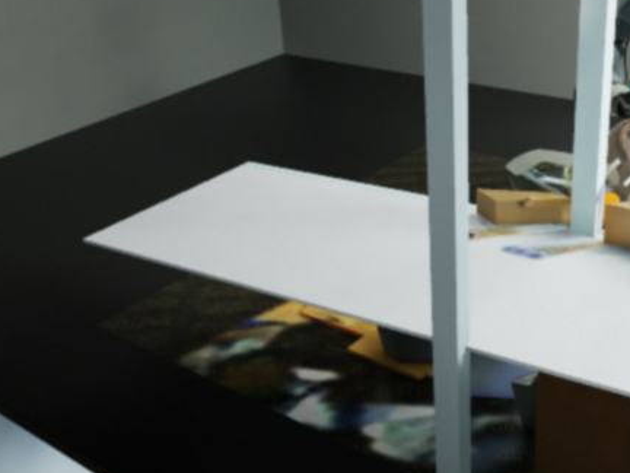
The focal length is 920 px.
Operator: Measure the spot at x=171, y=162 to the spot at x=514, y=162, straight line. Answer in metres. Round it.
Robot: 1.3 m
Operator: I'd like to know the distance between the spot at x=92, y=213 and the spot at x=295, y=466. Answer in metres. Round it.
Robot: 1.5 m
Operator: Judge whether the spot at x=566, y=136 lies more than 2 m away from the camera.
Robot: yes
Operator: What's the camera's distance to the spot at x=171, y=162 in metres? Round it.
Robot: 3.5 m
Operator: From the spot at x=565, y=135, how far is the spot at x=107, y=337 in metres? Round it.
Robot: 1.9 m
